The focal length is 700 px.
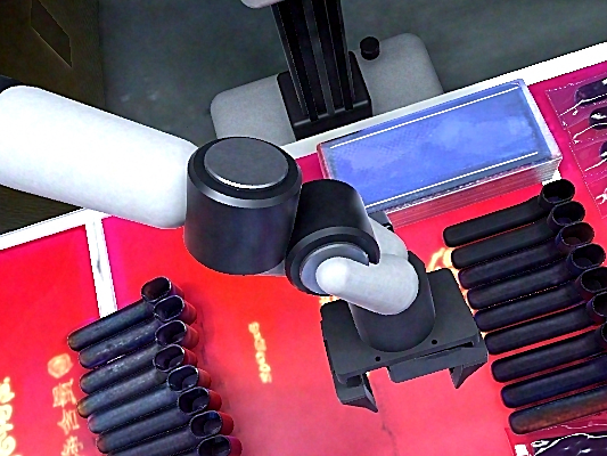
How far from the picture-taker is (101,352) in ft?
2.43

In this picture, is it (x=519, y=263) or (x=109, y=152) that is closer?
(x=109, y=152)

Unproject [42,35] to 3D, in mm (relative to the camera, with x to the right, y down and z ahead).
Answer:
(-547, -402, 1469)

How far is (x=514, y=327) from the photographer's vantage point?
68.9 cm

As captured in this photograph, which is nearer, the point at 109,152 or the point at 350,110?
the point at 109,152

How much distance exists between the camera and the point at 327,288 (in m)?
0.40

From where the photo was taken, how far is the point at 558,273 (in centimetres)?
69.7

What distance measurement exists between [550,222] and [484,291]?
0.309 ft

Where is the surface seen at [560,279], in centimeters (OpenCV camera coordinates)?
(25.7, 5.2, 69.5)

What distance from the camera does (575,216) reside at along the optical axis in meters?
0.71

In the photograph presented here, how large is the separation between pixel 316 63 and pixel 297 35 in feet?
0.26

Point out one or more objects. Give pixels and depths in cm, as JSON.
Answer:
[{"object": "blue-topped rectangular block", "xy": [502, 114], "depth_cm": 71.7}]

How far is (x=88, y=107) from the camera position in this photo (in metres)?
0.41

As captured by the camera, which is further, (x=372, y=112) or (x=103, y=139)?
(x=372, y=112)

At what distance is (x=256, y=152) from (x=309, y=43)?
76.5 centimetres

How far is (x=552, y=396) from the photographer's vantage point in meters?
0.67

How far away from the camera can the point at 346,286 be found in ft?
1.31

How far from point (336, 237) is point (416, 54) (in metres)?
1.11
